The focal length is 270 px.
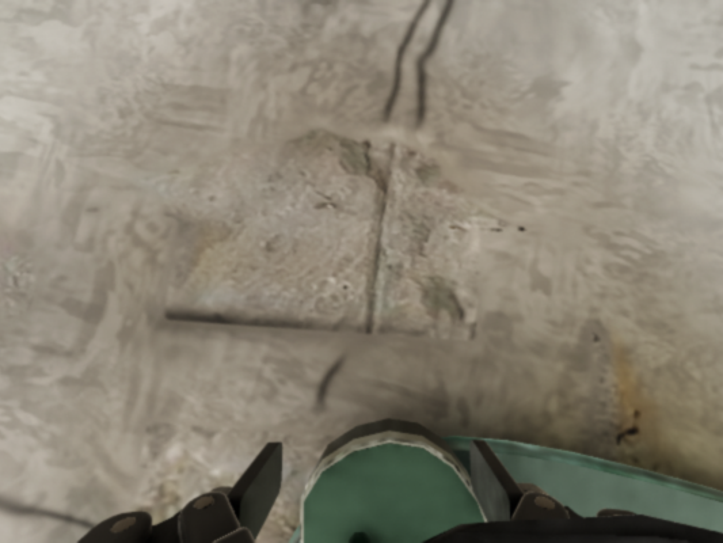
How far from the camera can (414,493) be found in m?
0.12

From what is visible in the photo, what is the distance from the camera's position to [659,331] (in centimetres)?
17.9

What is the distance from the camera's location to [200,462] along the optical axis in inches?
7.81

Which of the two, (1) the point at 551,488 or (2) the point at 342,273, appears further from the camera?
(2) the point at 342,273

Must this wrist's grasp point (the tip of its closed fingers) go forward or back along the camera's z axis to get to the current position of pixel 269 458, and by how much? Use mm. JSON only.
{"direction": "back", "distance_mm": 24}

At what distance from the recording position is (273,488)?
11.6 cm

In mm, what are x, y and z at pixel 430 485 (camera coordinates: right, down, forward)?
(32, 96, 119)

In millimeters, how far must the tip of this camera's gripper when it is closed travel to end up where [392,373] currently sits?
60

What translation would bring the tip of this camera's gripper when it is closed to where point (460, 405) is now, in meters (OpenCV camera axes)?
(0.063, 0.006, 0.050)

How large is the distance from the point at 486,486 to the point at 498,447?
0.05 metres

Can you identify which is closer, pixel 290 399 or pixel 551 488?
pixel 551 488

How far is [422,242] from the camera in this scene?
201 mm

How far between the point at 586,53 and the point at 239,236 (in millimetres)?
315

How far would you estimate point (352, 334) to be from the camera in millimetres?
199

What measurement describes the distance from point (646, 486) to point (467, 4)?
0.35 metres

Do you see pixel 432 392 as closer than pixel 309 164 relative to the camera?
Yes

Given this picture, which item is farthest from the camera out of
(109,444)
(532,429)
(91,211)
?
(91,211)

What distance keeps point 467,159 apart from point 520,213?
0.192ft

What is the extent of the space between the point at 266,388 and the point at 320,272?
0.302 ft

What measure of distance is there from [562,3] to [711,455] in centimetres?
36.0

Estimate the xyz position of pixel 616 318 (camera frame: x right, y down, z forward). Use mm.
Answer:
(187, 34, 182)

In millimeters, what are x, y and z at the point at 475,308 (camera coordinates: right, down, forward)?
(86, 27, 192)

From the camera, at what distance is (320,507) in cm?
12.3

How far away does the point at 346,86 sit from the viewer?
0.22 meters

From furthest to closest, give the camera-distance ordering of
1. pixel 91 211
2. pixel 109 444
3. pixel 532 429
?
pixel 91 211 → pixel 109 444 → pixel 532 429

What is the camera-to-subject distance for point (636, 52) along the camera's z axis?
203 mm

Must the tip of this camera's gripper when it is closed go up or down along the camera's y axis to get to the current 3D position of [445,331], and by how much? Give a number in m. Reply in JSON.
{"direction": "up", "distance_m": 0.044}
